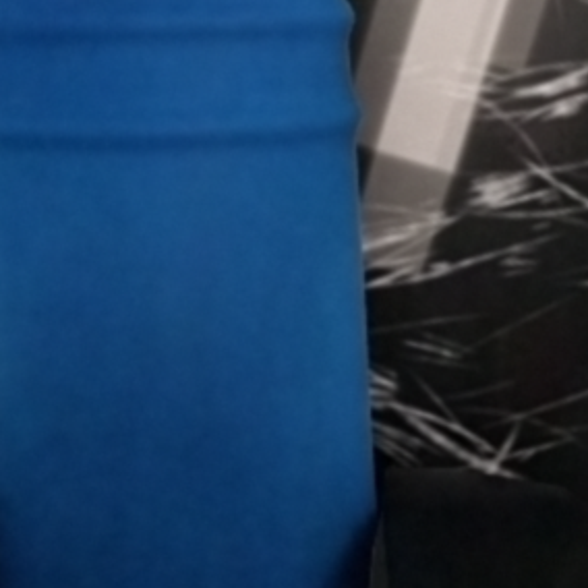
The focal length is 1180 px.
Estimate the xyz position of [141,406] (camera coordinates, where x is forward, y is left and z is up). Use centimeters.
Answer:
(5.6, 0.7, -0.5)

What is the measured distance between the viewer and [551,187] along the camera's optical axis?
9.1 cm

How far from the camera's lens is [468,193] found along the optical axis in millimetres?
91

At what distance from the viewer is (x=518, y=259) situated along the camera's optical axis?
0.303 ft

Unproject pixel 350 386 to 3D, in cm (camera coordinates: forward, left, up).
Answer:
(5.8, -0.3, -0.5)

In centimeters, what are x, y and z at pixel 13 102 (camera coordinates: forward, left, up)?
(5.6, 1.3, 0.9)

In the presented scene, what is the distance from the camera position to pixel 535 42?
0.088 meters

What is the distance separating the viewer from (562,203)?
0.298 feet

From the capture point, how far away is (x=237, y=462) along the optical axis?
0.185 feet

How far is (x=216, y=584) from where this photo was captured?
5.8 centimetres

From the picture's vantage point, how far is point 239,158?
0.180ft

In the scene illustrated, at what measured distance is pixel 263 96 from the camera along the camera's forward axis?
5.5 centimetres
